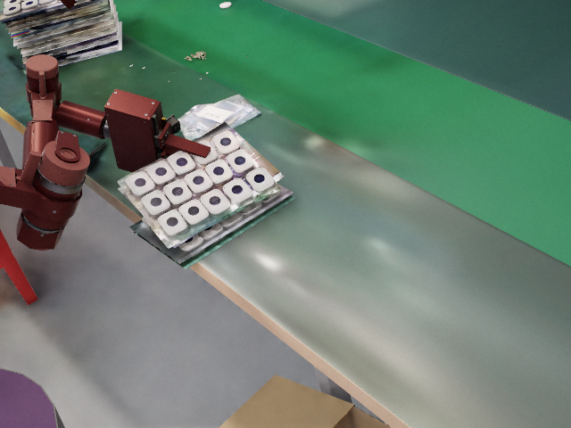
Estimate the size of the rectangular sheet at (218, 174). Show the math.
Actual span: about 22.3 cm
Endpoints: (143, 215), (259, 152)
Span in pixels = sqrt((259 - 143)^2 + (215 - 152)^2) = 132 px
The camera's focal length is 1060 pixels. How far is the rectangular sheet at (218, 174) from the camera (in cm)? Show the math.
Depth = focal length * actual span / span in pixels = 1060 * 22.3 / 132 = 179.1 cm
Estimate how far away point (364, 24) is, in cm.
225.0
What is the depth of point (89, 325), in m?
2.901
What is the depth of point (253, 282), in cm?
160.7
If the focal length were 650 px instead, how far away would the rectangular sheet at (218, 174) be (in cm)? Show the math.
Depth = focal length * actual span / span in pixels = 650 * 22.3 / 132 = 109.8 cm
